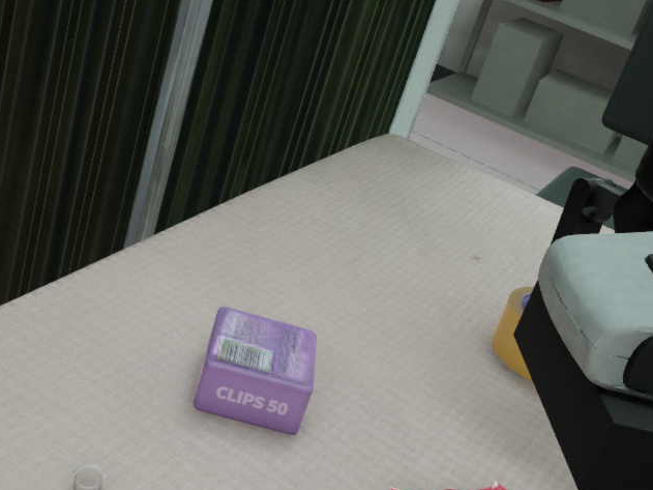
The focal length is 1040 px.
sensor-to-purple box near [265, 366] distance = 24.5 in
sensor-to-spot at [231, 356] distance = 24.4 in
sensor-to-spot at [621, 378] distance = 11.8 in
sensor-to-spot at [606, 122] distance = 88.5 in
sensor-to-spot at [568, 437] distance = 12.4 in
sensor-to-spot at [221, 314] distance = 26.1 in
more distant of the spot at [583, 415] / the spot at [592, 201] = The spot at [592, 201]
